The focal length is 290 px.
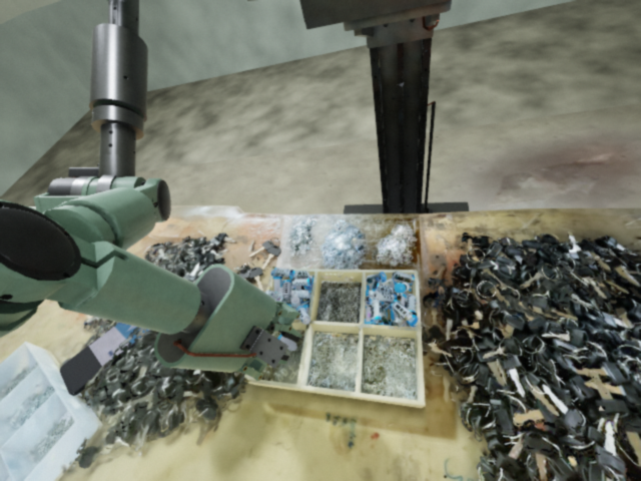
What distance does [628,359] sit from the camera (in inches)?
12.98

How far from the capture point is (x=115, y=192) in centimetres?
30.6

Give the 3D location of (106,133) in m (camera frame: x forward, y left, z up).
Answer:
(0.425, 0.309, 0.154)

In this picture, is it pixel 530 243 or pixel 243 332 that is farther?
pixel 530 243

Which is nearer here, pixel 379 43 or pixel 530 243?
pixel 530 243

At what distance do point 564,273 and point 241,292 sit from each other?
0.442m

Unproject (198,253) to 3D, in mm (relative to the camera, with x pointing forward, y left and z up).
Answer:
(616, 254, -26)

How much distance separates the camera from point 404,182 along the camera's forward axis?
3.338ft

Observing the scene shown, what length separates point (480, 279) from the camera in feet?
1.448

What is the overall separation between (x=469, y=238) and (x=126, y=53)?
60.7cm

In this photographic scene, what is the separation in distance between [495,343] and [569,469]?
0.131m

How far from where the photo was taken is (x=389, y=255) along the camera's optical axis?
20.51 inches

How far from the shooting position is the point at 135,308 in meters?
0.200

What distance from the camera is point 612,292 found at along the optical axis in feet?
1.342

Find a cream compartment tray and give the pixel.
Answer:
[415,331]

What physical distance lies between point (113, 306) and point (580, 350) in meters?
0.471

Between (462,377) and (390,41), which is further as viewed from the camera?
(390,41)

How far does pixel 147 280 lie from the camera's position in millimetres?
205
